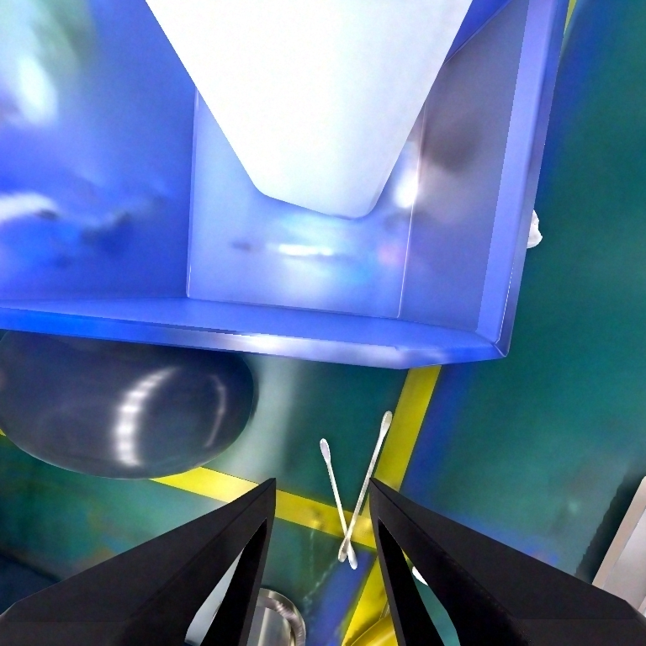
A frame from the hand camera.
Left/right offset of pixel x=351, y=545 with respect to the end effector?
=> Right: 0.6 inches.
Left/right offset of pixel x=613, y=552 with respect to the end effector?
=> Right: 5.6 inches.
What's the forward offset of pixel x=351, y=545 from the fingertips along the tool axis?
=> 0.5 inches.
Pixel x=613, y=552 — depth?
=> 3.9 inches.
